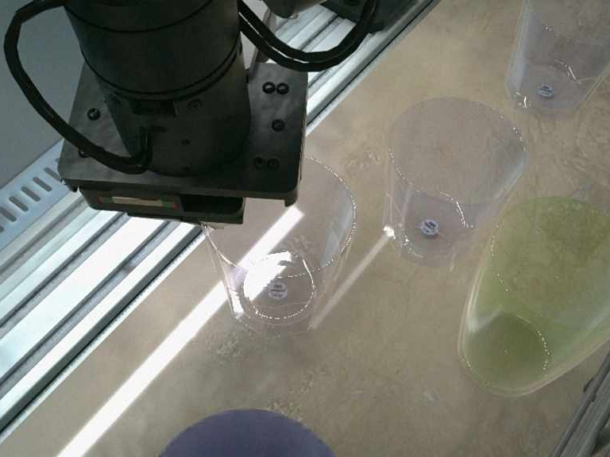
Which of the two, the green cup at [522, 314] or the clear cup at [441, 191], is further from the camera?
The clear cup.
The surface at [188, 209] or the surface at [113, 425]: which one is nearer the camera?
The surface at [188, 209].
depth from camera for the surface at [447, 401]
Report lengths in cm.
Roughly 45.5 centimetres.
